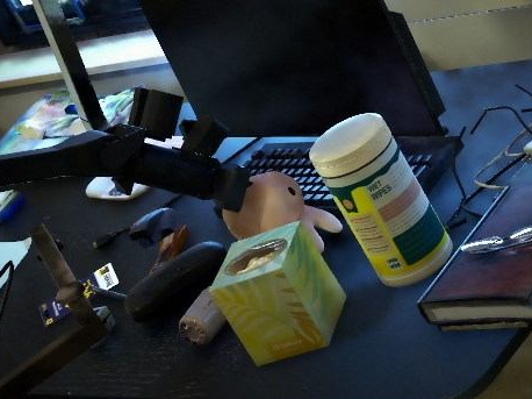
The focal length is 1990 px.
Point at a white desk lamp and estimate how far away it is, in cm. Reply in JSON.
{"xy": [49, 18], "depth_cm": 333.1}
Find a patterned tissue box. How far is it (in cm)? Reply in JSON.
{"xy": [280, 311], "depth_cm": 257.7}
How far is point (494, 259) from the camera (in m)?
2.452
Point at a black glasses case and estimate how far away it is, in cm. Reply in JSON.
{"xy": [198, 262], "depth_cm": 290.5}
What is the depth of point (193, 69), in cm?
306.9
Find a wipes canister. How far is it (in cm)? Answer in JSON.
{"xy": [371, 214], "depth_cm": 257.0}
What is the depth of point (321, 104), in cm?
289.6
